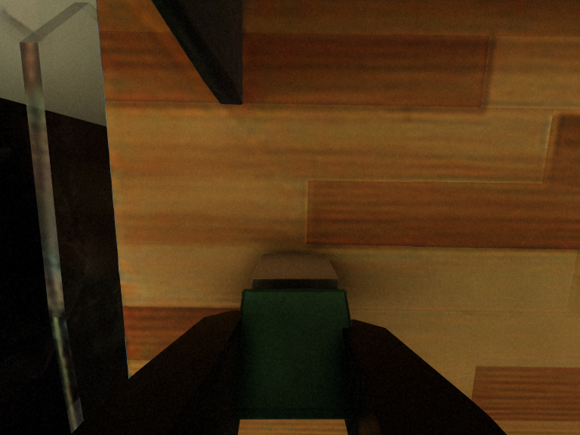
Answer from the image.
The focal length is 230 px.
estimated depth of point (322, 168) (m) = 0.100
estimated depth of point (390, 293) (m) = 0.108
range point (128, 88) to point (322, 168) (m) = 0.089
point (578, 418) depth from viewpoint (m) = 0.117
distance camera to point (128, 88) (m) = 0.096
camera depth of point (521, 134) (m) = 0.099
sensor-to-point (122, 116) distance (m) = 0.098
